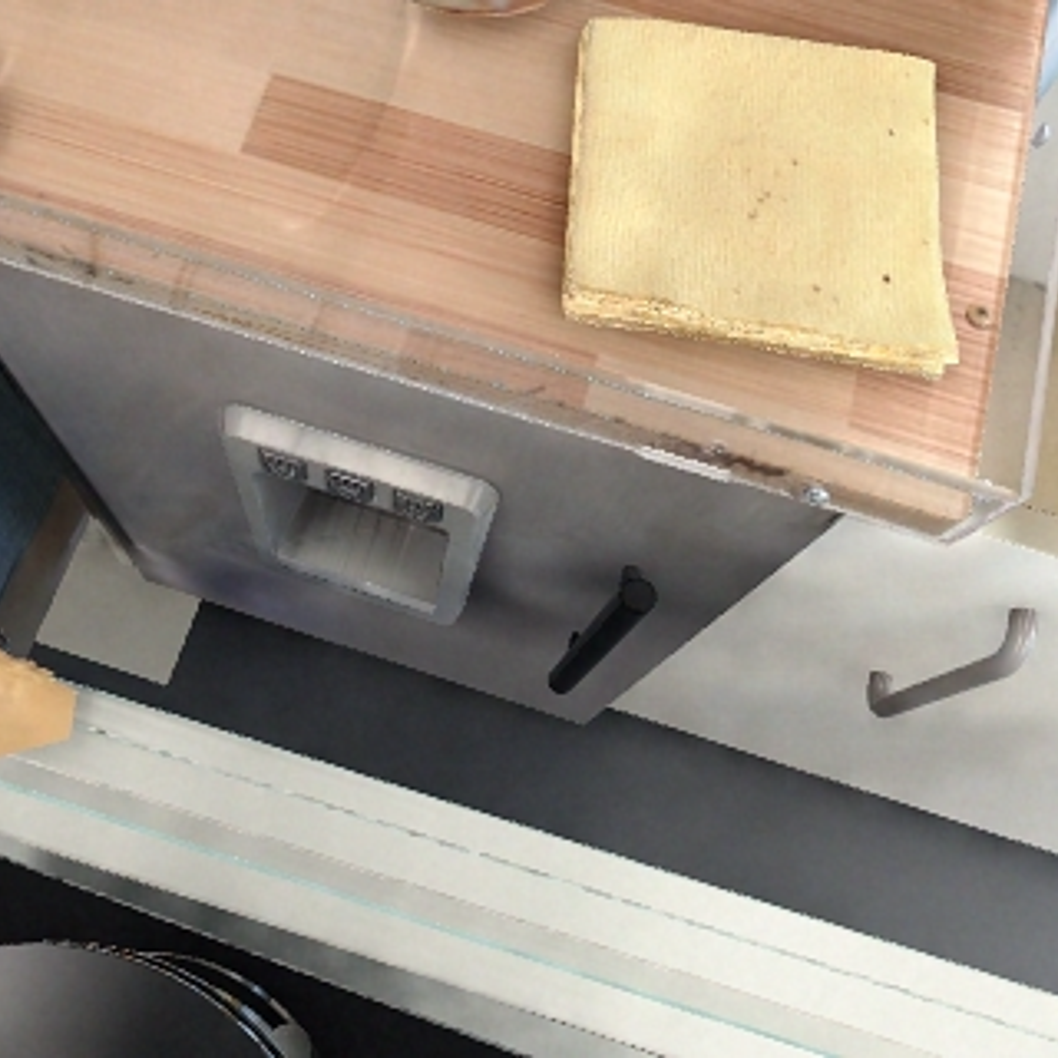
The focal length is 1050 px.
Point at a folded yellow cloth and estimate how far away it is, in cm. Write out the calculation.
Pixel: (755, 153)
Edge pixels: (572, 168), (938, 218)
Apparent span = sqrt((938 - 572)**2 + (218 - 168)**2) = 369 px
Real span ~ 10.3 cm
Distance = focal length * real span / apparent span = 1050 * 10.3 / 369 = 29.3 cm
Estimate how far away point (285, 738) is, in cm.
76.0
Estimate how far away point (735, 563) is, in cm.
39.5
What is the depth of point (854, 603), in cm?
43.9
